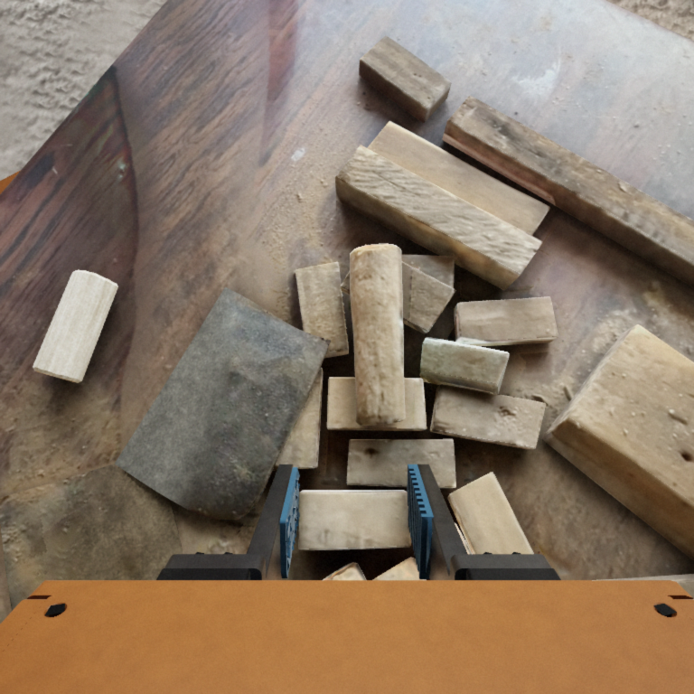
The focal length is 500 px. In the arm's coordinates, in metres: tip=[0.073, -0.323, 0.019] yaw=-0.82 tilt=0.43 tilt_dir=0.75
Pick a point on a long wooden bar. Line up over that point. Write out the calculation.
Long wooden bar: at (652, 220)
Spot straight below the gripper: (353, 488)
Gap right in the image ≈ 0.144 m
Gap up in the image ≈ 0.125 m
Image right, in the arm's axes = (cos(yaw), sin(yaw)) = (cos(-0.82), sin(-0.82)) = (0.682, -0.731)
Image up, in the arm's axes = (-sin(yaw), cos(yaw)) = (0.731, 0.682)
Move = gap right × image right + gap up × image up = 0.144 × (0.682, -0.731) + 0.125 × (0.731, 0.682) = (0.190, -0.020) m
Goal = tip + move = (0.073, -0.323) + (0.190, -0.020) = (0.263, -0.343) m
Distance to move = √(0.190² + (-0.020)²) = 0.191 m
Lined up to begin with (within 0.02 m)? 0.191 ≥ 0.02, so no
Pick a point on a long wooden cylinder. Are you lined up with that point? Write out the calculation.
Long wooden cylinder: at (370, 262)
Spot straight below the gripper: (353, 488)
Gap right in the image ≈ 0.007 m
Gap up in the image ≈ 0.092 m
Image right, in the arm's axes = (cos(yaw), sin(yaw)) = (cos(-0.82), sin(-0.82)) = (0.682, -0.731)
Image up, in the arm's axes = (-sin(yaw), cos(yaw)) = (0.731, 0.682)
Move = gap right × image right + gap up × image up = 0.007 × (0.682, -0.731) + 0.092 × (0.731, 0.682) = (0.072, 0.058) m
Goal = tip + move = (0.073, -0.323) + (0.072, 0.058) = (0.145, -0.265) m
Distance to move = √(0.072² + 0.058²) = 0.092 m
Lined up (within 0.02 m)? 0.092 ≥ 0.02, so no
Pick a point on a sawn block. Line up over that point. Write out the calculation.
Sawn block: at (434, 211)
Spot straight below the gripper: (353, 488)
Gap right in the image ≈ 0.037 m
Gap up in the image ≈ 0.127 m
Image right, in the arm's axes = (cos(yaw), sin(yaw)) = (cos(-0.82), sin(-0.82)) = (0.682, -0.731)
Image up, in the arm's axes = (-sin(yaw), cos(yaw)) = (0.731, 0.682)
Move = gap right × image right + gap up × image up = 0.037 × (0.682, -0.731) + 0.127 × (0.731, 0.682) = (0.118, 0.060) m
Goal = tip + move = (0.073, -0.323) + (0.118, 0.060) = (0.191, -0.263) m
Distance to move = √(0.118² + 0.060²) = 0.132 m
Lined up to begin with (within 0.02 m)? 0.132 ≥ 0.02, so no
